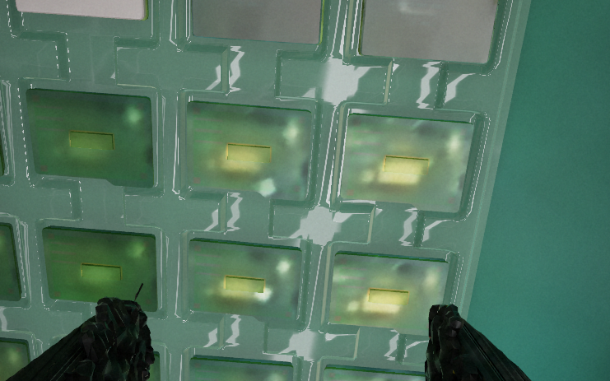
What's the camera's distance to pixel [197, 116]? Use cm. Round it. Reply in plain English. -> I'd estimate 17 cm.
Tell me if pixel [114, 347] is farther away than pixel [68, 233]. Answer yes or no. -> no
Where along the depth axis is pixel [203, 184], counting from the camera? Use cm. Round it. Reply in plain English. -> Approximately 18 cm.
Let me know whether pixel [384, 370] is farther from the camera than 50 cm. Answer yes or no. -> no
